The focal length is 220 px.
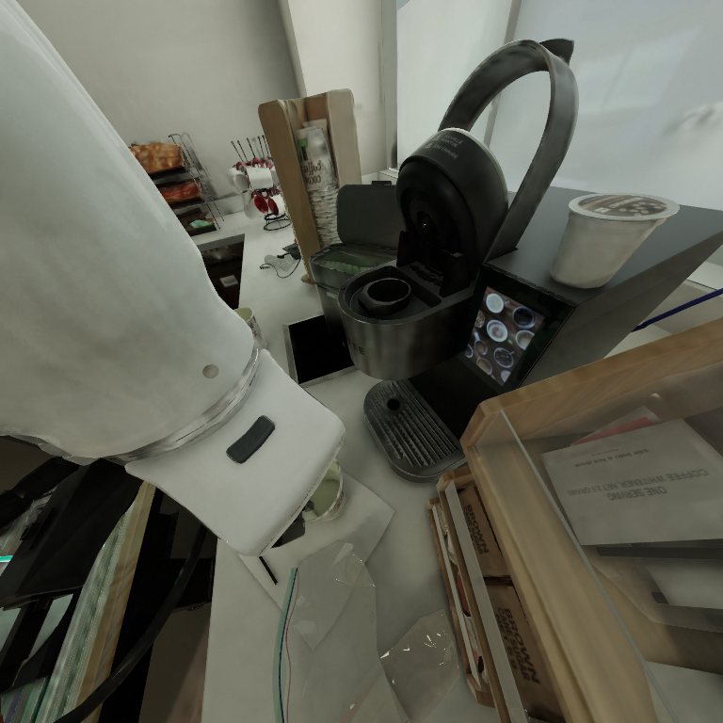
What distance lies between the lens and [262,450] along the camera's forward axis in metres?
0.097

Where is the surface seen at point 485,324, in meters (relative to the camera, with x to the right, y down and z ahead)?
(0.124, -0.037, 0.221)

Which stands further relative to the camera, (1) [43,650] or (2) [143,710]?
(2) [143,710]

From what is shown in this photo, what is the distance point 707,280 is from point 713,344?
0.725m

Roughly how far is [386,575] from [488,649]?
165 mm

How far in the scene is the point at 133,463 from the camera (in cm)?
9.0

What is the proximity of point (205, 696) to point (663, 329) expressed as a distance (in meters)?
1.040

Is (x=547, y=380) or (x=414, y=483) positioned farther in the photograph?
(x=414, y=483)

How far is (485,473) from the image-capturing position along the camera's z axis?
0.135 m

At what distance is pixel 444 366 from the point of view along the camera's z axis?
0.322 metres

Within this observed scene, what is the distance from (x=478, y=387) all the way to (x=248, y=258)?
4.145ft

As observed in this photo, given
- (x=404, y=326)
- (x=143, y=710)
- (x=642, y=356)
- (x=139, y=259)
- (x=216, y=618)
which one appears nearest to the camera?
(x=139, y=259)

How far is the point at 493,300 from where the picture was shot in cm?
20.1

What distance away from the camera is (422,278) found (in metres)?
0.256

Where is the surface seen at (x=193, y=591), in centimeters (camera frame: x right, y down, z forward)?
(-43.7, 59.8, 57.6)

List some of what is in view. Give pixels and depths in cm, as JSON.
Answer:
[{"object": "white coffee pod", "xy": [594, 235], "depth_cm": 13.5}, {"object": "drip plate", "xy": [390, 420], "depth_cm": 41.8}, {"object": "snack rack", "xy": [169, 166], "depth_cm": 129.7}, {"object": "clear plastic bag", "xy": [346, 680], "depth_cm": 23.7}, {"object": "wooden condiment organizer", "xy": [572, 641], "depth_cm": 8.4}]

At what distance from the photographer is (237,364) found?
0.101m

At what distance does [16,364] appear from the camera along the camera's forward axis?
52mm
